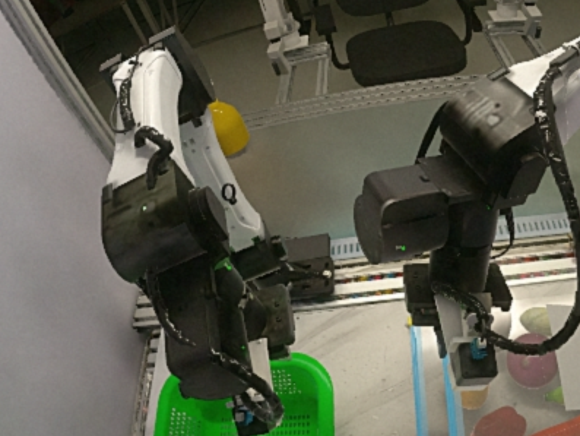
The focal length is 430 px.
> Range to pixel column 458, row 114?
30 centimeters
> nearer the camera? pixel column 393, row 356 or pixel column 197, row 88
pixel column 197, row 88
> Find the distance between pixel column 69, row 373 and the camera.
60 centimeters
